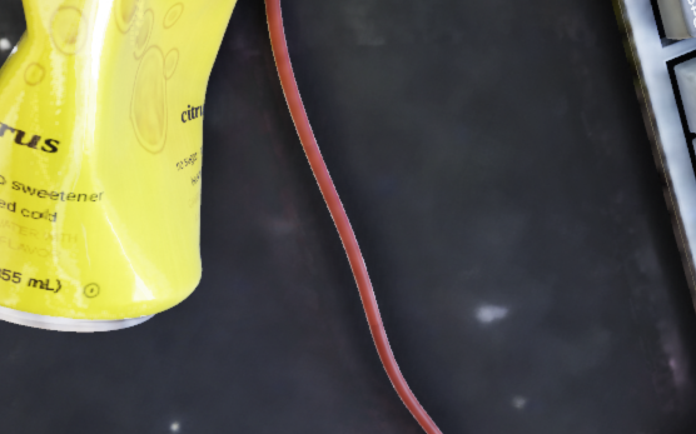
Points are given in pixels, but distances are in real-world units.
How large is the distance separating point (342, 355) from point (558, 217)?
0.239ft

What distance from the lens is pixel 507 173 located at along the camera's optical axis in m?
0.26

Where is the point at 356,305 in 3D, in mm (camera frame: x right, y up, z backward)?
(2, -25, -269)

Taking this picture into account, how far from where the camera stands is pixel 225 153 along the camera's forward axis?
0.827 feet

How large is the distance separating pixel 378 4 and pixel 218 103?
4.8cm

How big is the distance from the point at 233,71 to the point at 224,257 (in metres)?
0.05

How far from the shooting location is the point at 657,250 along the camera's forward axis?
268mm

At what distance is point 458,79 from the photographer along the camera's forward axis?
0.25 m

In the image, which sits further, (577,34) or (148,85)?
(577,34)

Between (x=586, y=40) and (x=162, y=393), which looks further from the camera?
(x=162, y=393)

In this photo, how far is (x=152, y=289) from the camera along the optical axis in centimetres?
19.7

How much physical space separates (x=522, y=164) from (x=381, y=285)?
51mm

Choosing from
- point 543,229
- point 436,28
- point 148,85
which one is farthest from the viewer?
point 543,229

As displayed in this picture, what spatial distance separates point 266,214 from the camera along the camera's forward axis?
0.26m

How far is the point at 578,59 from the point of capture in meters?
0.25

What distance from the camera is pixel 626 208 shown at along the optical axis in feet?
0.86

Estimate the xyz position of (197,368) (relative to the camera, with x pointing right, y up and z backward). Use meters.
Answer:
(-0.044, -0.044, -0.274)
